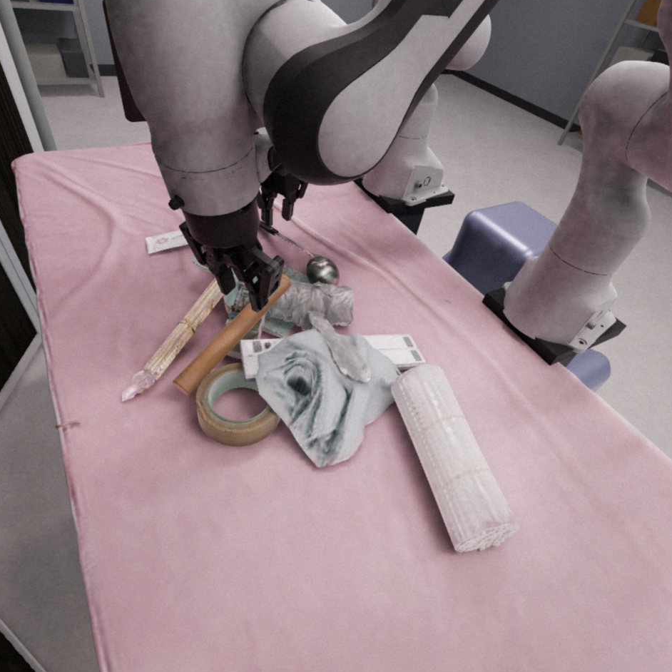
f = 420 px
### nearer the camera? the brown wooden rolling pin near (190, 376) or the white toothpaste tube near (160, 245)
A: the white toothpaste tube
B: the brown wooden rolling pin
B

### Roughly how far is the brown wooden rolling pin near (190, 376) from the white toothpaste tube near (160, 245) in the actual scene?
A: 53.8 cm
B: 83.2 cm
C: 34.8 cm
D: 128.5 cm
C

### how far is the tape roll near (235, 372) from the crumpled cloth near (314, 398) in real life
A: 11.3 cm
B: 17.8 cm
A

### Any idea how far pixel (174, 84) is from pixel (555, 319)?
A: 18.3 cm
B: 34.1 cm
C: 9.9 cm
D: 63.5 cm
D

